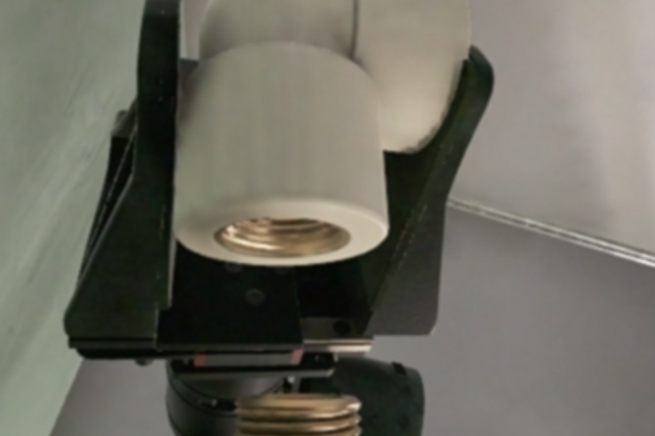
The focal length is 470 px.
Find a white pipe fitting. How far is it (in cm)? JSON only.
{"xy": [329, 58], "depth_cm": 7.1}
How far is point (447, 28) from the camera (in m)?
0.080
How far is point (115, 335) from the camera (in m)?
0.114
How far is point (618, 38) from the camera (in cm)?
60.2
